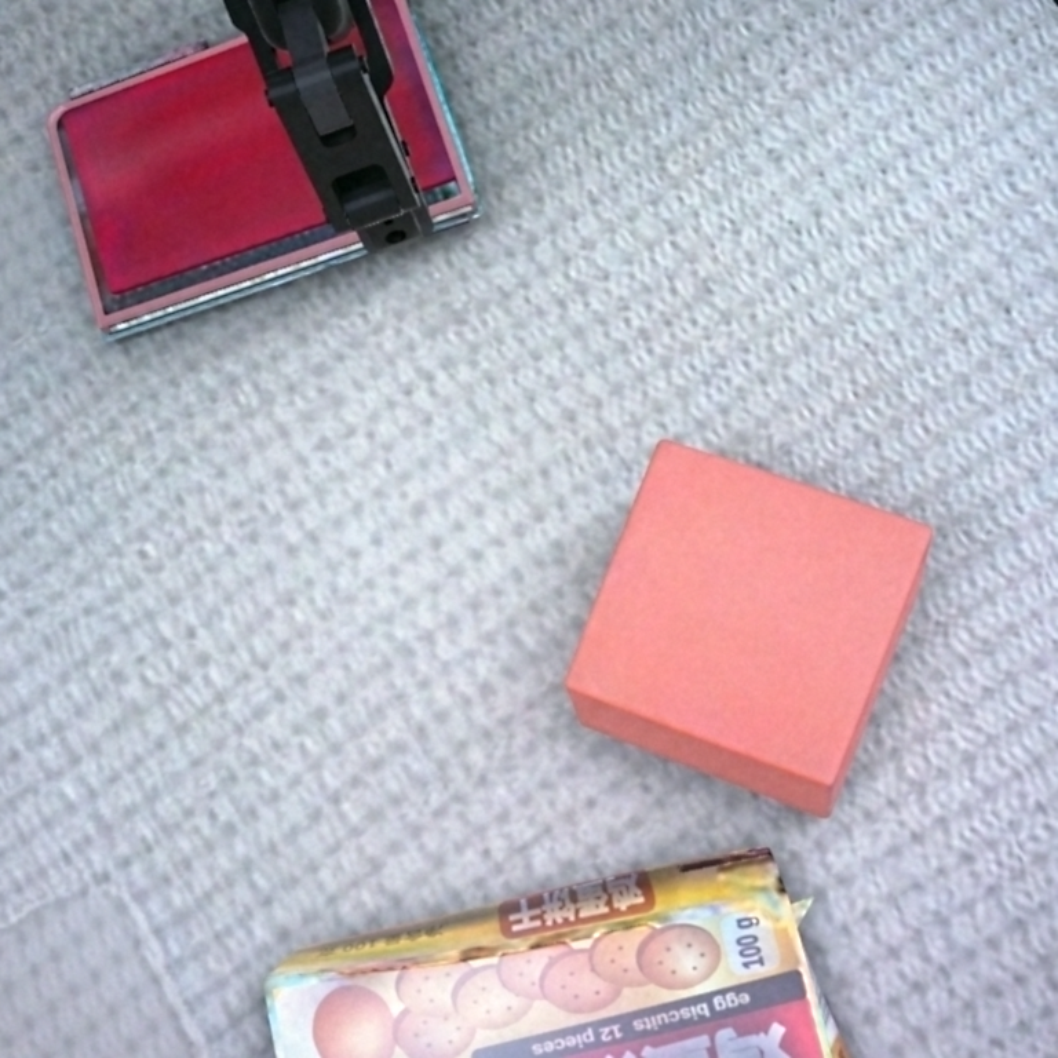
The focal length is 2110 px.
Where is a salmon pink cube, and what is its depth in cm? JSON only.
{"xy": [729, 659], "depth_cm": 53.2}
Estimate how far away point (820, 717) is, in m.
0.524
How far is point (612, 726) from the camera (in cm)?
57.8
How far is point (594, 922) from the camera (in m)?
0.573
